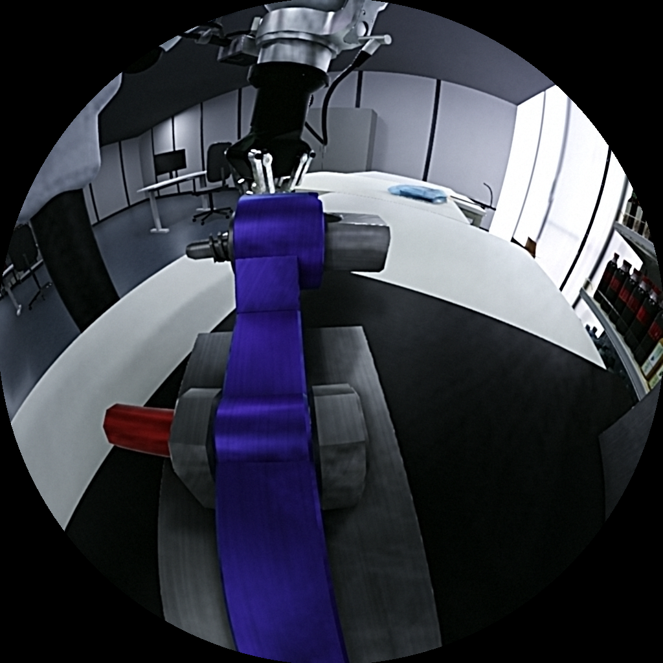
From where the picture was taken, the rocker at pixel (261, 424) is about 0.036 m away.
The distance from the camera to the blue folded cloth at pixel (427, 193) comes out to 0.645 m.
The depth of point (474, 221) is 0.944 m.
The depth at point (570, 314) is 0.224 m.
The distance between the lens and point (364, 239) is 0.067 m.
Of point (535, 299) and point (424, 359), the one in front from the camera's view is point (424, 359).
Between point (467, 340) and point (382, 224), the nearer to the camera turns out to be point (382, 224).
